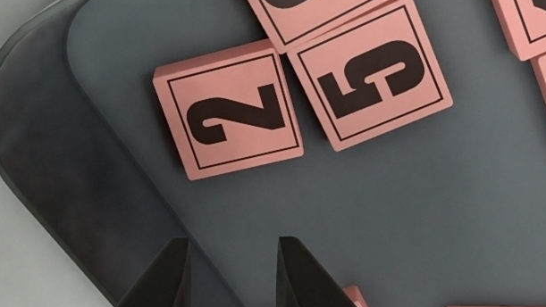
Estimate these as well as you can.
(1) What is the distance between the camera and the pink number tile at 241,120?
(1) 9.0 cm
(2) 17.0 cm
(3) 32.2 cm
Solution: 2
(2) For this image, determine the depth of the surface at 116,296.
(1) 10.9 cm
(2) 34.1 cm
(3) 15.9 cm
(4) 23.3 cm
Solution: 3
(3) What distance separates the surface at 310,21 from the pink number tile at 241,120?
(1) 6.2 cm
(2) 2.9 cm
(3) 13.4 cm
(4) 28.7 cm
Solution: 2
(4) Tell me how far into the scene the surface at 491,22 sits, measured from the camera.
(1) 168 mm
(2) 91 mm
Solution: 1
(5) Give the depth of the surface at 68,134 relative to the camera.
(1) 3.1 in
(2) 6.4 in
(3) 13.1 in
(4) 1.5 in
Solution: 2
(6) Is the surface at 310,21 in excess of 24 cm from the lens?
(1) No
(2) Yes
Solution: 1
